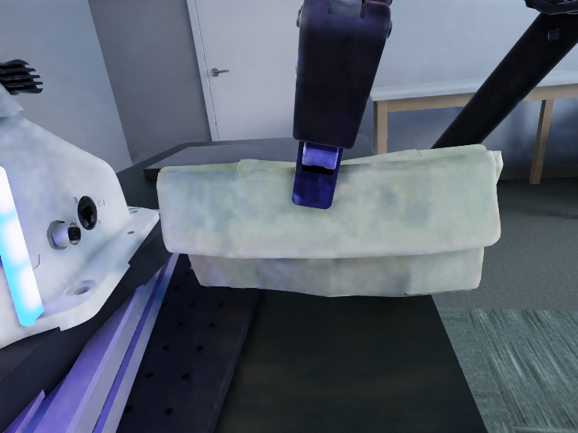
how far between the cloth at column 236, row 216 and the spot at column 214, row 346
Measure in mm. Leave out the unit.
104
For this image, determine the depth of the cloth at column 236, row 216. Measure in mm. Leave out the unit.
202
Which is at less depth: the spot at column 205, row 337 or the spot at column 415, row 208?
spot at column 415, row 208
